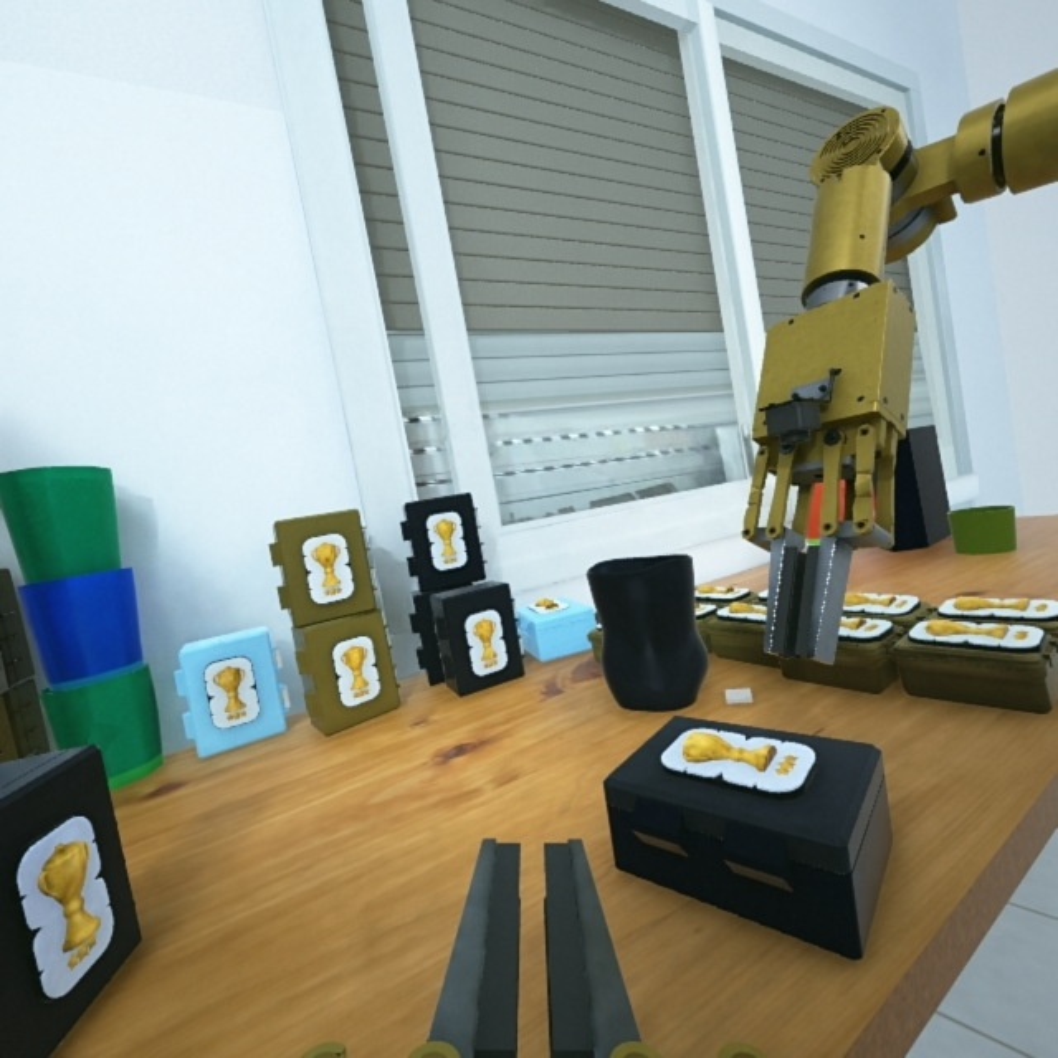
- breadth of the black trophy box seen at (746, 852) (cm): 9.8
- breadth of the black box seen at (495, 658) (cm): 9.9
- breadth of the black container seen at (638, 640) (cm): 8.9
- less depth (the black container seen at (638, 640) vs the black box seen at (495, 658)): black container
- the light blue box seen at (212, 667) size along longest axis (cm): 12.4
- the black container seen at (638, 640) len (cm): 16.2
